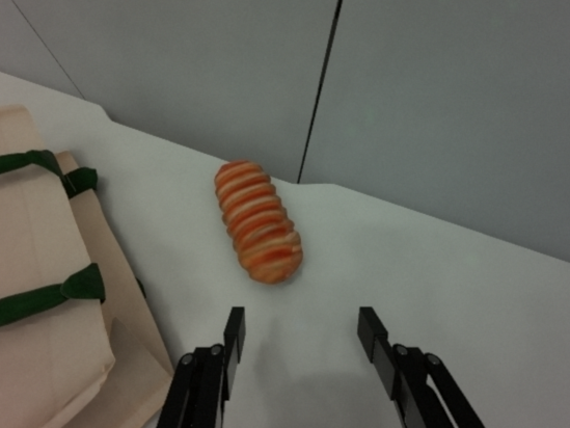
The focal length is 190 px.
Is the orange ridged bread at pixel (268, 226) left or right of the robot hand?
Left
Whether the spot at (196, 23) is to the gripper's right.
Nope
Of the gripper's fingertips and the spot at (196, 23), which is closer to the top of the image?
The spot at (196, 23)
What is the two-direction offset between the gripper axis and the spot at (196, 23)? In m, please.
Left 0.091 m and up 0.213 m
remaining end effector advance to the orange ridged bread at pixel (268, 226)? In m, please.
~0.085 m
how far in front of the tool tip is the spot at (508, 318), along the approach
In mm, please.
~70 mm
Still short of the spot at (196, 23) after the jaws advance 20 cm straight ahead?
Nope
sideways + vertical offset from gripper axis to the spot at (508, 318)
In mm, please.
Right 207 mm and down 63 mm
